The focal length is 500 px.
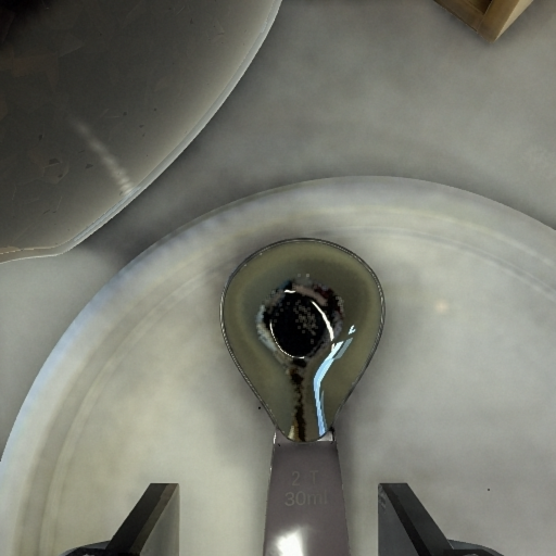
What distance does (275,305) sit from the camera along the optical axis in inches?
6.49

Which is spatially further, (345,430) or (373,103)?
(373,103)

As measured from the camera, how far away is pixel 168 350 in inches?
6.52

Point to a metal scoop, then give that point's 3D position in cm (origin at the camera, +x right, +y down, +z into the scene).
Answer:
(303, 330), at (0.9, 1.8, 16.7)

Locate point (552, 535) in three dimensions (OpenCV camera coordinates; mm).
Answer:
(86, 81, 157)

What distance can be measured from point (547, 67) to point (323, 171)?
0.319 feet

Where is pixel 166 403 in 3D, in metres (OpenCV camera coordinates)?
(-0.037, 0.042, 0.166)

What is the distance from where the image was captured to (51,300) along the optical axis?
0.18 metres

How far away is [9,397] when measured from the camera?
170 millimetres

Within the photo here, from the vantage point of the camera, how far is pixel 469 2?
187 mm

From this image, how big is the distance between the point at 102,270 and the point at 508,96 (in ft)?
0.54

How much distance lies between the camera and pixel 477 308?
0.555ft

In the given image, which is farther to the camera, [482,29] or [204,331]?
[482,29]

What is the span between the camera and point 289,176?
0.18m

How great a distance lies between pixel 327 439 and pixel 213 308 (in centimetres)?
5.6

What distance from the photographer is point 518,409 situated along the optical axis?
6.48 inches

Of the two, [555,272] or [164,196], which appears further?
[164,196]

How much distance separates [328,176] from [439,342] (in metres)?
0.07
